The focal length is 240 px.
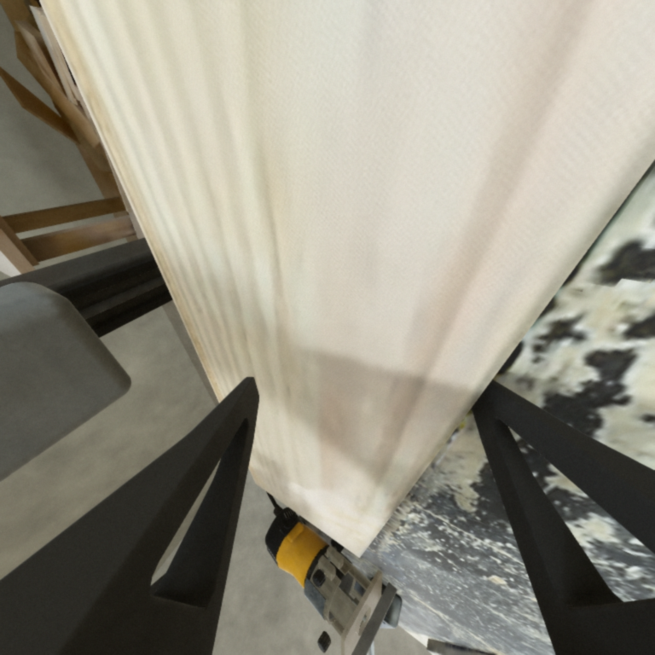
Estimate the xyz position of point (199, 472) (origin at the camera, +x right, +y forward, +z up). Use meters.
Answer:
(-0.031, 0.058, -0.035)

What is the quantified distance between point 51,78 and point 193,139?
4.399ft

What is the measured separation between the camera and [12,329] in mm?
235

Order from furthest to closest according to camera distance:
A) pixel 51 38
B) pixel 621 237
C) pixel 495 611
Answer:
pixel 51 38
pixel 495 611
pixel 621 237

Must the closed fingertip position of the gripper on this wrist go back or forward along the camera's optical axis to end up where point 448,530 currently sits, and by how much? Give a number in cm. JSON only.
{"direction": "forward", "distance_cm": 10.0}

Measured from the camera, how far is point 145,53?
0.08m

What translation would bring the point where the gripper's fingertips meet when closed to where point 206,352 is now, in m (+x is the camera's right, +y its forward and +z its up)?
(-0.111, 0.090, 0.005)

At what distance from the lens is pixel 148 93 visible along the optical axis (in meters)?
0.09

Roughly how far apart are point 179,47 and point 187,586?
0.16m

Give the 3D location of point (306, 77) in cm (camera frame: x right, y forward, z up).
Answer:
(-0.5, 6.1, 6.3)

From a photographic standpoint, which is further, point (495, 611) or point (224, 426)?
point (495, 611)

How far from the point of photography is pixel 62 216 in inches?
49.35

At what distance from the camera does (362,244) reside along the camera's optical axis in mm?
78

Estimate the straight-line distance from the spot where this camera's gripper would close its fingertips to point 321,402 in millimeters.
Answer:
56

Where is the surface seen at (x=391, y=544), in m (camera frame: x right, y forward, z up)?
(0.077, 0.293, -0.262)

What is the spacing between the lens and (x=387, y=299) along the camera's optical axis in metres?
0.09

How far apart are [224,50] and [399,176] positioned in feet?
0.20

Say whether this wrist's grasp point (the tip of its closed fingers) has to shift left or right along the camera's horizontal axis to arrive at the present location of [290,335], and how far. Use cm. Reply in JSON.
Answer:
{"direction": "left", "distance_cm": 3.5}

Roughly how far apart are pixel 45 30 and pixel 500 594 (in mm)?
1526

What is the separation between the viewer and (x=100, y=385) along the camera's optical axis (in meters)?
0.31

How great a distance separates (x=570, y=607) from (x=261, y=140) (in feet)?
0.51

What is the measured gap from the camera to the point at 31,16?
0.82 m

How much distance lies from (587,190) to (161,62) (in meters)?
0.12

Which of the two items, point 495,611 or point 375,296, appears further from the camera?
point 495,611

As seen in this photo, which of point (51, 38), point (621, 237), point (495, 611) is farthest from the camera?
point (51, 38)

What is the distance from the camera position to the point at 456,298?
73mm

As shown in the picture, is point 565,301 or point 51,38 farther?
point 51,38
